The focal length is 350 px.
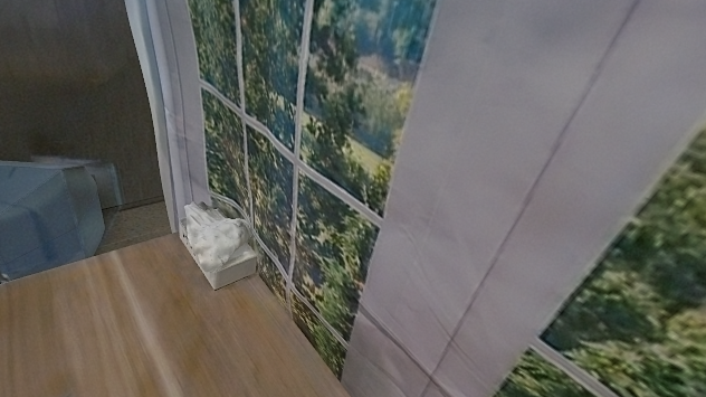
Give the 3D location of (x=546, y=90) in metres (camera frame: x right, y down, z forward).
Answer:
(0.109, -0.061, 0.191)

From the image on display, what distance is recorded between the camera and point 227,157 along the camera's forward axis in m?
0.580

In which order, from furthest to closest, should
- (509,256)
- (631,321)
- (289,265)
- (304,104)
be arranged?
(289,265) > (304,104) > (509,256) > (631,321)

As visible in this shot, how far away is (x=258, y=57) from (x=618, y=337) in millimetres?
406

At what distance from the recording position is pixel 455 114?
0.237 meters

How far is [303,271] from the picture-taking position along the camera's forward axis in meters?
0.471

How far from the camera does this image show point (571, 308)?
0.219m

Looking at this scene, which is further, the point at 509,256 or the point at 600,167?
the point at 509,256

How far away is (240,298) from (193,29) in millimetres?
400

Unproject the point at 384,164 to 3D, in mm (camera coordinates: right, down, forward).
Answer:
(27, -29, 296)

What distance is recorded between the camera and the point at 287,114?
0.379 metres

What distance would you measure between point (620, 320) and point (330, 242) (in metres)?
0.273

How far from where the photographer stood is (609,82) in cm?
17.0

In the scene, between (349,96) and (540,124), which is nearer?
(540,124)

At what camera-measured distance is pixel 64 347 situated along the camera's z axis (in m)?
0.449

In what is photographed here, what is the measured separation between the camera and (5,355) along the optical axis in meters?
0.429

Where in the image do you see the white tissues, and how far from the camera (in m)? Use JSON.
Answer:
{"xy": [216, 249], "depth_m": 0.539}

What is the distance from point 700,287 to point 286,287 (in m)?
0.454
